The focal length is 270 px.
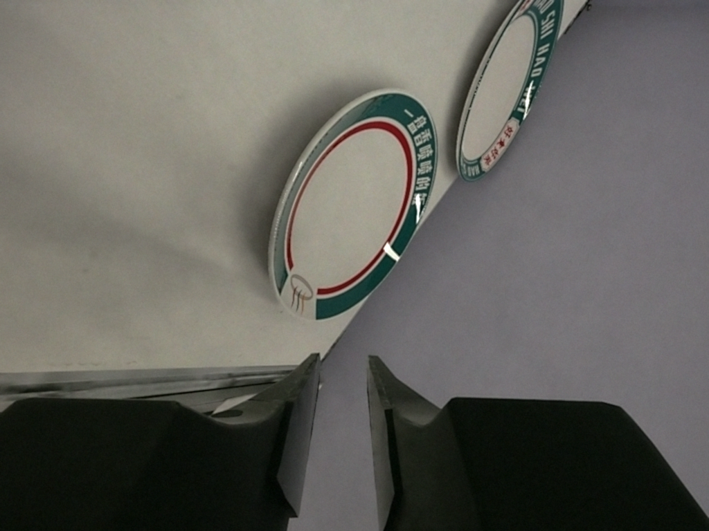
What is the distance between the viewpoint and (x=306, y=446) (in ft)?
0.351

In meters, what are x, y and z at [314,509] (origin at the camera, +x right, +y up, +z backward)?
(-0.056, -0.343, -0.377)

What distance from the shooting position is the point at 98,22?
0.319ft

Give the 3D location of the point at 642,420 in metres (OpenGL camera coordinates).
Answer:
(0.296, -0.160, -0.277)

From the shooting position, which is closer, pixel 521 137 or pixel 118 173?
pixel 118 173

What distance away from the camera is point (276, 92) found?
154 mm

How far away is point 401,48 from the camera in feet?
0.658

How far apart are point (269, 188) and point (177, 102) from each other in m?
0.067

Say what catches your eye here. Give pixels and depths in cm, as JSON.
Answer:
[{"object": "white round plate", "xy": [508, 72], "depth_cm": 32.6}]

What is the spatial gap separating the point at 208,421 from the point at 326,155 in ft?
0.553

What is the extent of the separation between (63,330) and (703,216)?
580mm

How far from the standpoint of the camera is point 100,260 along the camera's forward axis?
0.444ft

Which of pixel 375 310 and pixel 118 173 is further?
pixel 375 310

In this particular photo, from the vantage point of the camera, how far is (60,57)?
95mm

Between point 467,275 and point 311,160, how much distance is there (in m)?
0.307

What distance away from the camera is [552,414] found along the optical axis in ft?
0.099

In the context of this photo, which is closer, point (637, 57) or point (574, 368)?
point (574, 368)

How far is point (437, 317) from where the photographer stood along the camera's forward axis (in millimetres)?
389
